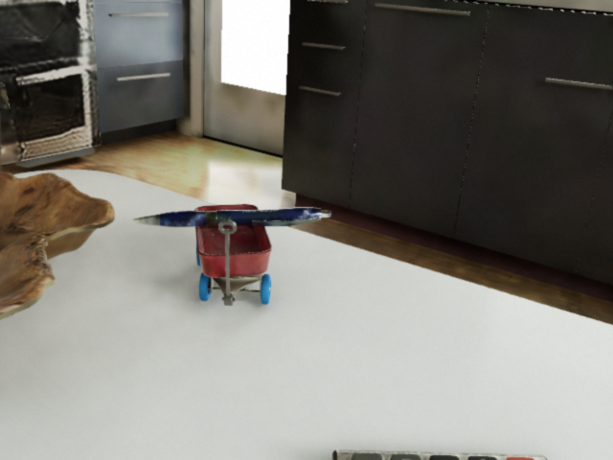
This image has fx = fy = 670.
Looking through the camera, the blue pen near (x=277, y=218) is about 484 millimeters away.
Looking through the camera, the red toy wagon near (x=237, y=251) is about 483 millimeters away.
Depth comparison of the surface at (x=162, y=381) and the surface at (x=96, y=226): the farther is the surface at (x=96, y=226).
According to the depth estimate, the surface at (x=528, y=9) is 1941 millimeters from the camera.
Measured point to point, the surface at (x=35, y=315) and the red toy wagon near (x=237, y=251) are 141 millimeters apart.
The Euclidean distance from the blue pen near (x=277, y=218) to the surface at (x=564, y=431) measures 235 millimeters.
